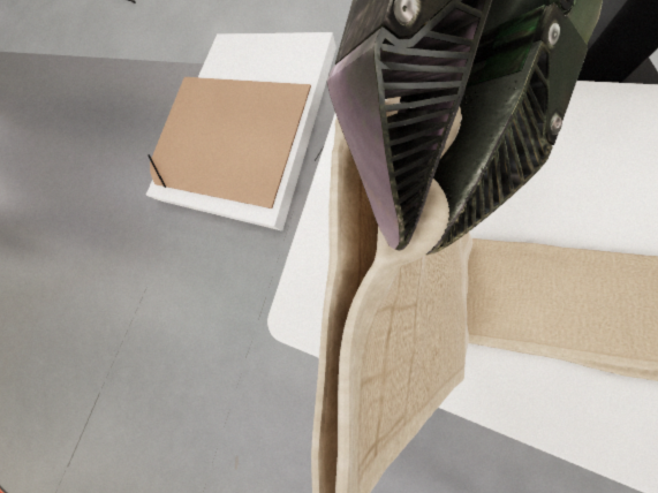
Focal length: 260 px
The Euclidean distance from the brown board at (202, 143) to the long brown towel strip at (372, 393) measures 1737 mm.
The photo places the brown board at (202, 143) at a depth of 1497 mm.
The spot at (576, 283) is at a depth of 381 mm.
The segment joining the spot at (172, 355) and the white box at (287, 60) has a length of 1813 mm.
